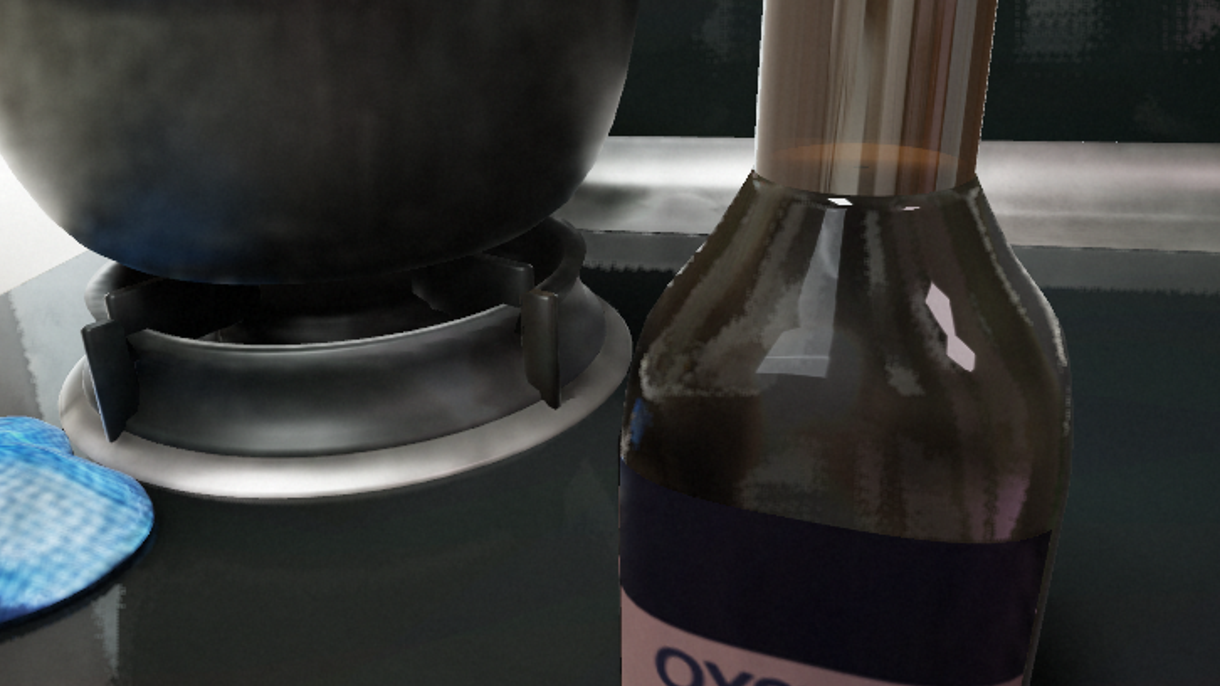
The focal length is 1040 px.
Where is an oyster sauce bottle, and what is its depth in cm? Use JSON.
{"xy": [846, 295], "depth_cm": 14.1}
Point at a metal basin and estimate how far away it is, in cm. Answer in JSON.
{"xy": [172, 94], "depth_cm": 26.7}
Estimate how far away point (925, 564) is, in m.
0.15
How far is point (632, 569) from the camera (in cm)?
17.4
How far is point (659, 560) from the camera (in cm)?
16.7
